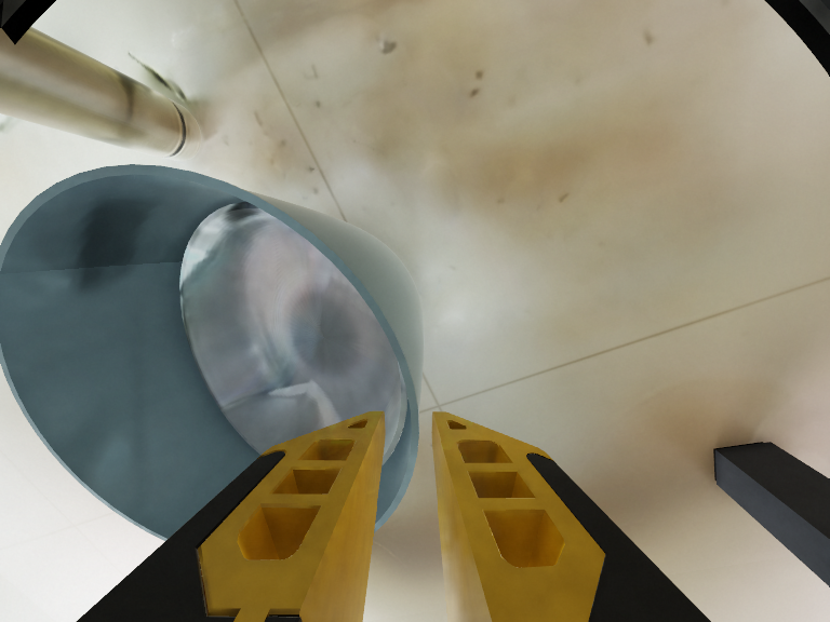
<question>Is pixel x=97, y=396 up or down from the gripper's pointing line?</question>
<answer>Down</answer>
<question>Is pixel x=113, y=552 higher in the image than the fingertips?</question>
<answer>No</answer>
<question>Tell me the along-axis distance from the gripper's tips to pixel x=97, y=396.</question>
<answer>Roughly 3.8 cm</answer>
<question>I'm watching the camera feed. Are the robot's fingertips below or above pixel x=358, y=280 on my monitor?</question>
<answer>Below</answer>
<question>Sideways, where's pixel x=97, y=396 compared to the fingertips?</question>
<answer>Left: 16.6 cm</answer>
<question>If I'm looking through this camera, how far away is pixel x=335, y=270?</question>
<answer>Roughly 15.4 cm</answer>
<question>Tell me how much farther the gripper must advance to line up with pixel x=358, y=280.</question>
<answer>Roughly 0.7 cm</answer>
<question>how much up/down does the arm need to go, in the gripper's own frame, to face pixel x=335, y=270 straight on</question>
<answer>Up: 3.7 cm</answer>
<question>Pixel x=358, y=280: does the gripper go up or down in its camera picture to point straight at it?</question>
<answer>Up</answer>
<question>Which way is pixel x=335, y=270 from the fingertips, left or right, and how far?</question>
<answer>Left: 4.5 cm</answer>
